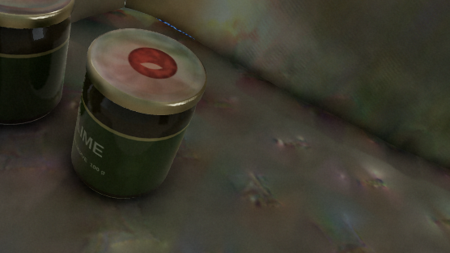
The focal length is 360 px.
In this image, is the jar at (129, 152) narrower than 30 mm?
Options: No | Yes

No

Looking at this picture, how long is the jar at (129, 152)?
Options: 47 mm | 75 mm

75 mm

What depth would a depth sensor at the camera report for the jar at (129, 152)?
Options: 89 mm | 144 mm

144 mm

